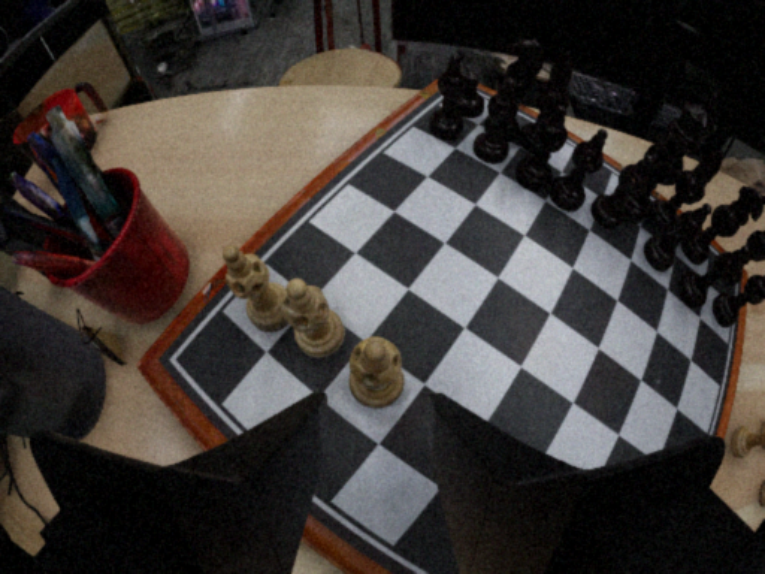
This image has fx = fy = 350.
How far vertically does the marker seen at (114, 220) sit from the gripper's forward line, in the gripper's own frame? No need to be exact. up: 6 cm
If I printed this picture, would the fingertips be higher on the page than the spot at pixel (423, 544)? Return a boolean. true
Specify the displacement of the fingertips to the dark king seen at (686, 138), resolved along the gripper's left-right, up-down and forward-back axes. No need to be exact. right: 19 cm; up: 12 cm; forward: 7 cm
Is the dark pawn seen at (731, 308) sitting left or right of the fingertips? right
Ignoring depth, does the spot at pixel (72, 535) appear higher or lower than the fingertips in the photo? lower
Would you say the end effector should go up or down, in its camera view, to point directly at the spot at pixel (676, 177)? up
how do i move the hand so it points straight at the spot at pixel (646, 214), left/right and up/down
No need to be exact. right: 21 cm; up: 7 cm
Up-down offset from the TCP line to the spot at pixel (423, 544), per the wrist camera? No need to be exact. down: 10 cm
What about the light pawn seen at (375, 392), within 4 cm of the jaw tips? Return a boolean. false
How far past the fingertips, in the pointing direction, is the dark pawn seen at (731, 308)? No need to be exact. around 8 cm
